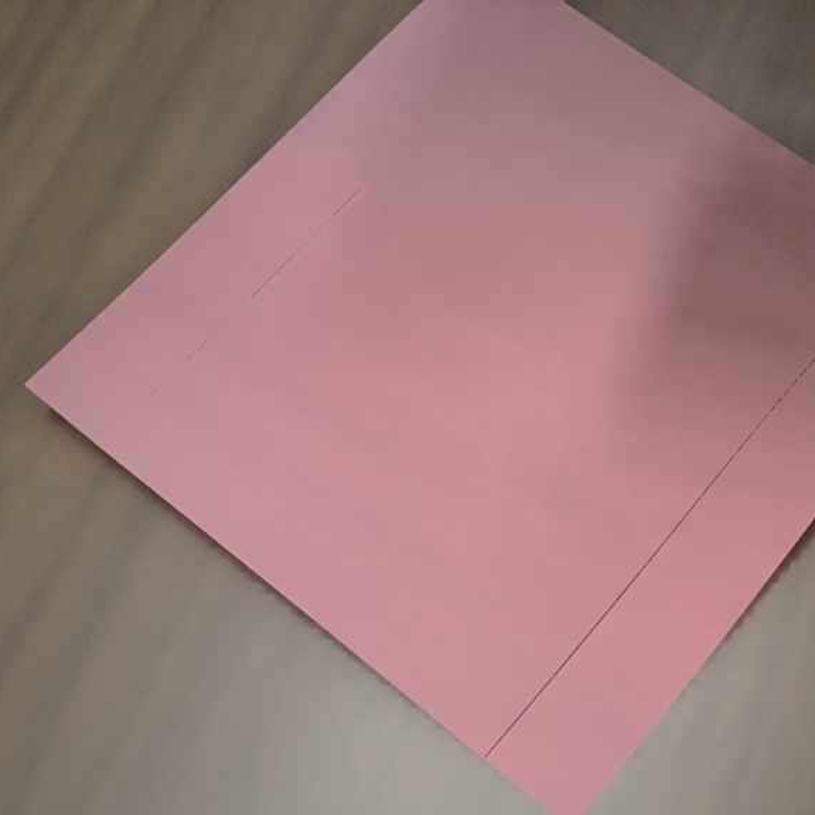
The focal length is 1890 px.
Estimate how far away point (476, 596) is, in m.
0.194
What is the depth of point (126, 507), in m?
0.202
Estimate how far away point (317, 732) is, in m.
0.190
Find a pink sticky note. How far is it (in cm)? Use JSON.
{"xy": [379, 403], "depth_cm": 20.3}
